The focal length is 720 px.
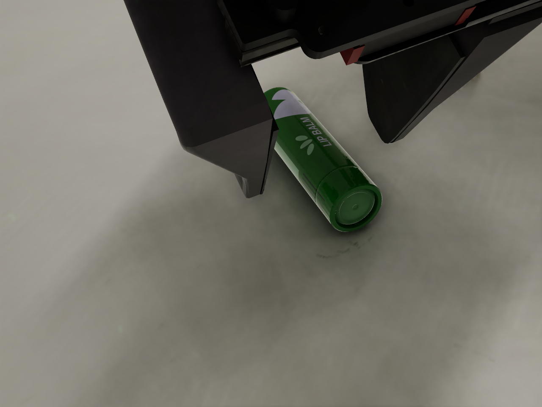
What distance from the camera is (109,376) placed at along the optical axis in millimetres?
210

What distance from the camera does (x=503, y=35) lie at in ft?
0.59

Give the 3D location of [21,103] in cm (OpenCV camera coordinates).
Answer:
(-11.3, -4.5, 32.5)

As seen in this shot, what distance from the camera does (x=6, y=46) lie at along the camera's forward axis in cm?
36.7

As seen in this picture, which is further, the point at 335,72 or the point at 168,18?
the point at 335,72

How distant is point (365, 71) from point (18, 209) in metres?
0.14

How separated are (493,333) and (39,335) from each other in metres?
0.14

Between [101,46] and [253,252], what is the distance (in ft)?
0.55

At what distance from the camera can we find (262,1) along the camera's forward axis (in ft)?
0.48

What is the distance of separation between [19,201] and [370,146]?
0.443ft

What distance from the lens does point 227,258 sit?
23.8 centimetres

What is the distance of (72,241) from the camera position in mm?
254

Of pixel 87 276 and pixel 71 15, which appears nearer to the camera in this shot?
pixel 87 276

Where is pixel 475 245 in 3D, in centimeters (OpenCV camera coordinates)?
(6.5, 1.3, 22.9)

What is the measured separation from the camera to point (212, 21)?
16.7 cm

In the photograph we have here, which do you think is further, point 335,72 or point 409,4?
point 335,72

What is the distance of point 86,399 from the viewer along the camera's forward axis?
205 millimetres
